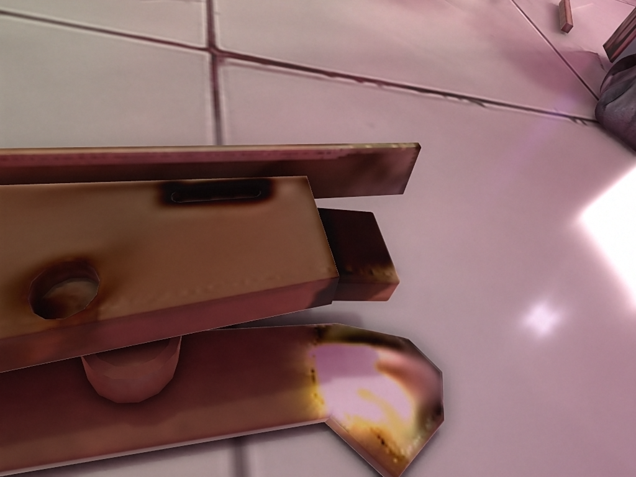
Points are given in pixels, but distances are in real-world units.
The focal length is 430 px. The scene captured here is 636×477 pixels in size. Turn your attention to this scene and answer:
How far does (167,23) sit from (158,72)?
44 mm

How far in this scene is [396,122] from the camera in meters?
0.23

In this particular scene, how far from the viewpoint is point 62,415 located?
0.330ft

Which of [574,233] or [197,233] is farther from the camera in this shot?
[574,233]

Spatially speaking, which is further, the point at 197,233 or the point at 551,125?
the point at 551,125

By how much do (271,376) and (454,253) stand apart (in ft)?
0.33

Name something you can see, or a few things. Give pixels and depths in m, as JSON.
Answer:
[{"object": "small reddish-brown stick", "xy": [564, 12], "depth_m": 0.433}]

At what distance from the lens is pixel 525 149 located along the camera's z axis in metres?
0.26

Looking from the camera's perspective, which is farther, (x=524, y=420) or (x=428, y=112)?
(x=428, y=112)

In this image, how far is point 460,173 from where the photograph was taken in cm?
22.3

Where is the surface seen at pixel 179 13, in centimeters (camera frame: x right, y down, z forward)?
(-7.5, -12.2, 23.3)

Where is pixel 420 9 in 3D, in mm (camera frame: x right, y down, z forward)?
(81, -182, 343)

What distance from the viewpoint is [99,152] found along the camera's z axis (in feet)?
0.36

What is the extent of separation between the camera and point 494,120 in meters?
0.27

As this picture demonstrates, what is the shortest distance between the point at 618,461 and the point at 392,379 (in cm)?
8.9

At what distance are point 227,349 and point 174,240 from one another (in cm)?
3.9

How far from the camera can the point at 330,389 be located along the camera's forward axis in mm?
124

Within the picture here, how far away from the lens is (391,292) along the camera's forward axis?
0.11 meters
